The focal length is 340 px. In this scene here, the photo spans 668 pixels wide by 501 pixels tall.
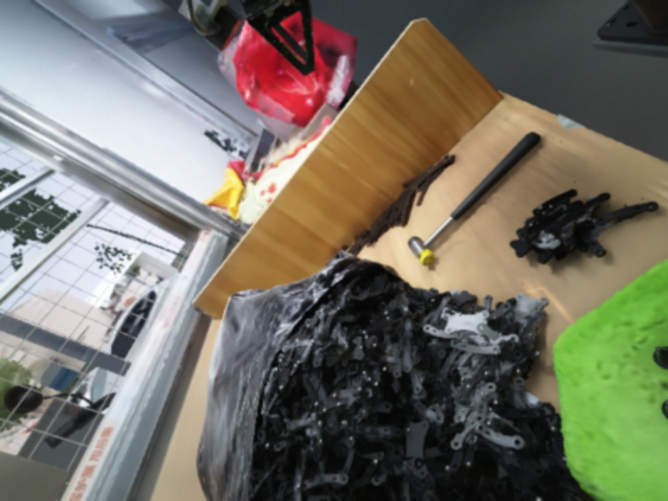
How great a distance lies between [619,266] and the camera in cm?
33.6

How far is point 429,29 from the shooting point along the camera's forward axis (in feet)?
1.811

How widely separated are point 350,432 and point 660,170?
15.08 inches

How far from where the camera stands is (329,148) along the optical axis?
65.3 cm

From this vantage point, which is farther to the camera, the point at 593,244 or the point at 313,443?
the point at 593,244

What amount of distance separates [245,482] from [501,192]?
0.476 meters

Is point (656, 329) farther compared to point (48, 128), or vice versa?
point (48, 128)

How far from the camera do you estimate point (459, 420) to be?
0.315 m

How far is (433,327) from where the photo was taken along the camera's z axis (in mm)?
393

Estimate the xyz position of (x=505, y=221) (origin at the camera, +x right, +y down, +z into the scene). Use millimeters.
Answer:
(219, -37, 468)

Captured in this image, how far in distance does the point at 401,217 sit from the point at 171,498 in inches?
25.21

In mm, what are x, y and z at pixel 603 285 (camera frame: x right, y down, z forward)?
(242, 32, 338)

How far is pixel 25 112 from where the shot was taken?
2.773 ft

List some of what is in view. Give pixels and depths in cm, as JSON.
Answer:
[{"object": "wooden divider board", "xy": [324, 219], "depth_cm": 74.2}, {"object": "dark brown flat bars", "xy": [441, 163], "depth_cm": 64.5}]

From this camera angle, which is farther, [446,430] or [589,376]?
[446,430]

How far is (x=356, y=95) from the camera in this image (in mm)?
602

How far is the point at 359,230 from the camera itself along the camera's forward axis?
760mm

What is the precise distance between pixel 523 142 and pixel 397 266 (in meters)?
0.254
